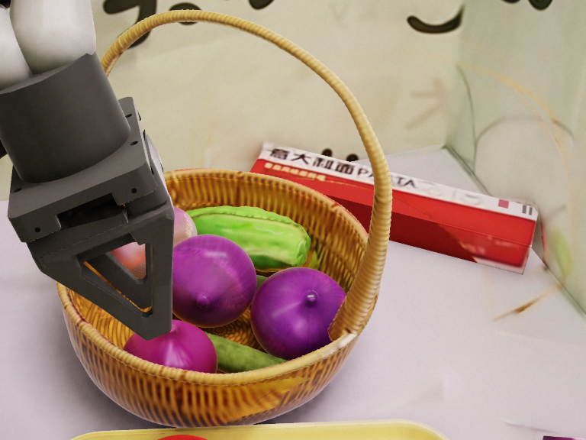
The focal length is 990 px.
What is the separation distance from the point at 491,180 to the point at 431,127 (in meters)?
0.093

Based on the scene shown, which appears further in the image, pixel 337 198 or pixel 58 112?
pixel 337 198

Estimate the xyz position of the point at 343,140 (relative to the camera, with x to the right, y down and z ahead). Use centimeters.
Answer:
(5.4, -8.5, 105.8)

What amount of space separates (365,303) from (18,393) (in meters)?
0.285

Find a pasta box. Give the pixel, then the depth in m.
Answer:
(510, 237), 0.938 m

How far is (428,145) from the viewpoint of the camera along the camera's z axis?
111.6cm

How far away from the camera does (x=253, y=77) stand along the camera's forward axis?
97.2 cm

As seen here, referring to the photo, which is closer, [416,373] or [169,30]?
[416,373]

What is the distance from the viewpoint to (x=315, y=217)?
89.2 centimetres

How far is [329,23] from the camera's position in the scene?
3.201ft

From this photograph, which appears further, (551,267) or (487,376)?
(551,267)

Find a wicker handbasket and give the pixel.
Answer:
[172, 401]

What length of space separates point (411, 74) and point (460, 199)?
0.469 feet

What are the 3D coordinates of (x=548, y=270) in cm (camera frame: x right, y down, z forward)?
(24.8, 4.8, 96.1)

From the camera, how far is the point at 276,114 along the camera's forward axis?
3.296 feet

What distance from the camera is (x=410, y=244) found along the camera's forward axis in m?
0.971

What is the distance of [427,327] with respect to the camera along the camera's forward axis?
88.3cm

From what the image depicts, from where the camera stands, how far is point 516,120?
1006 millimetres

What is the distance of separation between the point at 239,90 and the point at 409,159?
0.743ft
